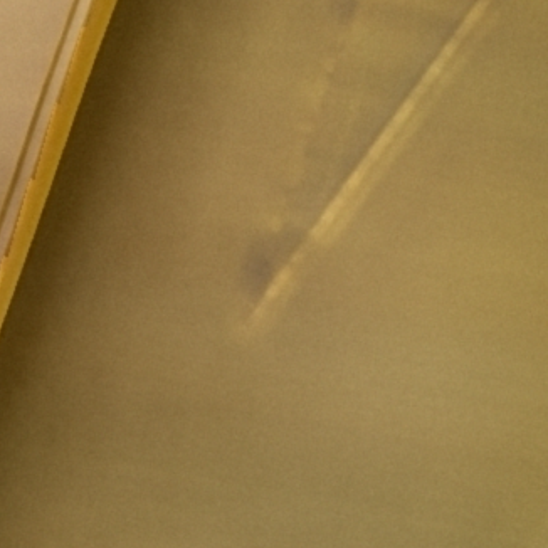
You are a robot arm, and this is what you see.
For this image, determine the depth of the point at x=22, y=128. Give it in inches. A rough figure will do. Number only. 12
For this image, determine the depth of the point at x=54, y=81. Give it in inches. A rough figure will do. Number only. 10
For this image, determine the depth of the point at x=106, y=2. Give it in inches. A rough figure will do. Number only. 12
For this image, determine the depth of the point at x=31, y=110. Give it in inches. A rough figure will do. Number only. 12
